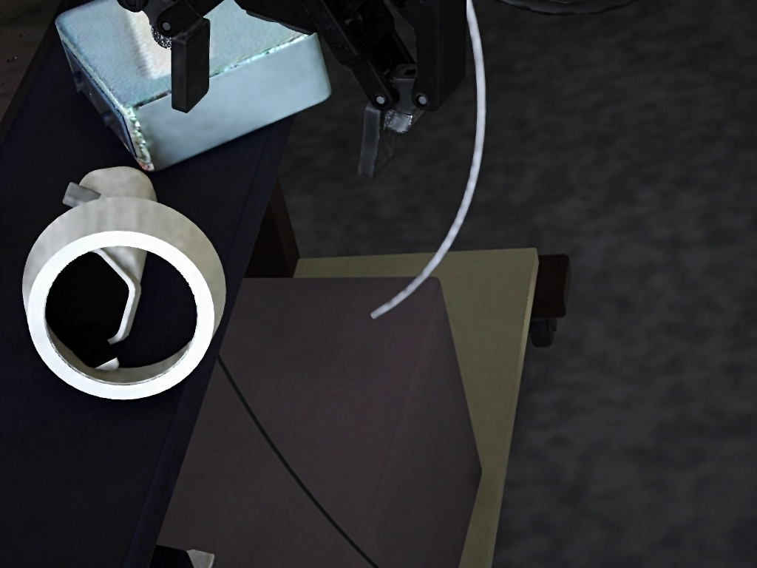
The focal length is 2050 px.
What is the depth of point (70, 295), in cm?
95.0
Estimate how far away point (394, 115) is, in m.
0.837
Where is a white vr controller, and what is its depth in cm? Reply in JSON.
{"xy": [87, 291], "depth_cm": 94.9}
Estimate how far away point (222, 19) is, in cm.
109.9
